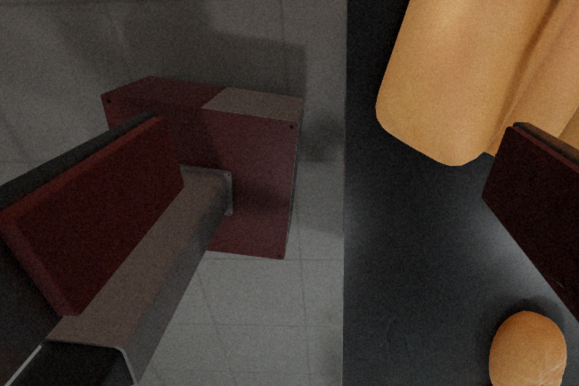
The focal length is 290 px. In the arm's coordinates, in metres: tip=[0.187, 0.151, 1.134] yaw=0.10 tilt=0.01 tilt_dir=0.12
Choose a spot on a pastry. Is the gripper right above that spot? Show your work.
Pastry: at (452, 92)
Going straight down, the gripper lands at: (329, 17)
Gap right in the image ≈ 0.057 m
Gap up in the image ≈ 0.000 m
Image right, in the arm's axes = (cos(yaw), sin(yaw)) = (cos(0.10), sin(0.10)) = (0.995, 0.100)
Image up, in the arm's axes = (-sin(yaw), cos(yaw)) = (-0.100, 0.995)
Move = gap right × image right + gap up × image up = 0.057 × (0.995, 0.100) + 0.000 × (-0.100, 0.995) = (0.057, 0.006) m
Goal = tip + move = (0.187, 0.151) + (0.057, 0.006) = (0.244, 0.157) m
Distance to move = √(0.057² + 0.006²) = 0.057 m
Lined up (within 0.02 m)? 0.057 ≥ 0.02, so no
